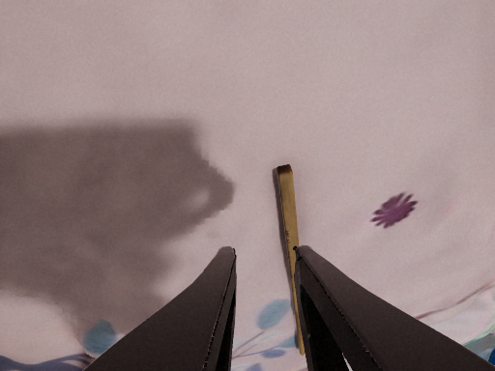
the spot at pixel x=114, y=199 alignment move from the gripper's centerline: Left: 66 mm and up: 5 mm.
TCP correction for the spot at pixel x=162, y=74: Left: 36 mm and up: 59 mm.
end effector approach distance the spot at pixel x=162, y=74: 27 mm.
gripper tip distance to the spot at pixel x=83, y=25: 96 mm.
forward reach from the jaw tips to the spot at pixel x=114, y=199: 36 mm.
